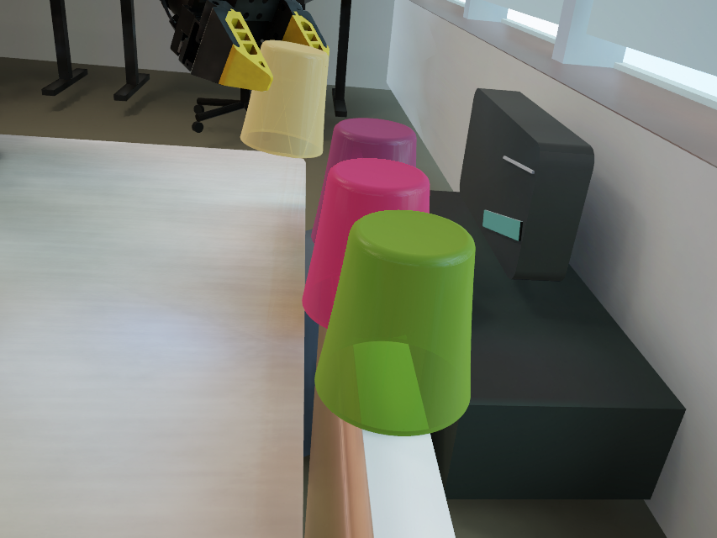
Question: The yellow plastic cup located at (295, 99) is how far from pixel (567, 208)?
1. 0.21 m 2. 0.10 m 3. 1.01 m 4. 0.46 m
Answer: 3. 1.01 m

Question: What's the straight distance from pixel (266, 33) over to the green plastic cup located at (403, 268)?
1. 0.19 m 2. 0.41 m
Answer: 2. 0.41 m

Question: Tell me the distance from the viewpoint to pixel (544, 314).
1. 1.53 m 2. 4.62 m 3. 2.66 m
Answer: 1. 1.53 m

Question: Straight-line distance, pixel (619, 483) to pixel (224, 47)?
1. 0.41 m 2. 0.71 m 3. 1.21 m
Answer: 3. 1.21 m

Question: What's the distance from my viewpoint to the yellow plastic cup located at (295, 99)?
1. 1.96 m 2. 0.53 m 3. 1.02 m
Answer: 2. 0.53 m

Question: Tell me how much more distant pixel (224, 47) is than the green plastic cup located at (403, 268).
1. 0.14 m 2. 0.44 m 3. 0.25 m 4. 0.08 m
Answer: 3. 0.25 m

